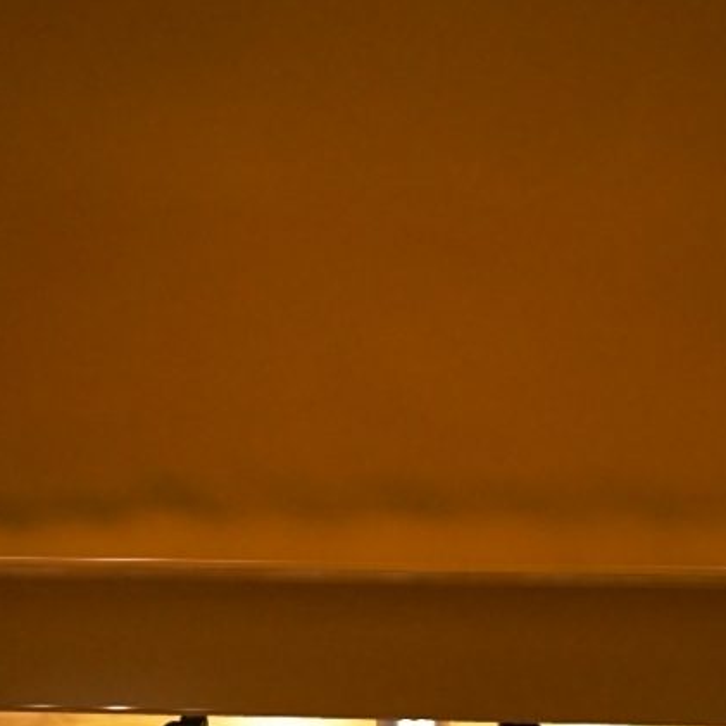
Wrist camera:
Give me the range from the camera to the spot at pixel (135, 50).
8.3 cm

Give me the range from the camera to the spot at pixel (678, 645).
7.8 cm

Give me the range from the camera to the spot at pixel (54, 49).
8.4 cm

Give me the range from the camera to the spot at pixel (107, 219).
7.8 cm

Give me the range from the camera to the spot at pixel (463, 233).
7.5 cm

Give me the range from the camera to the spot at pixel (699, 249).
7.4 cm

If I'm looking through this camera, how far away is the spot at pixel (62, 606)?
8.2 cm

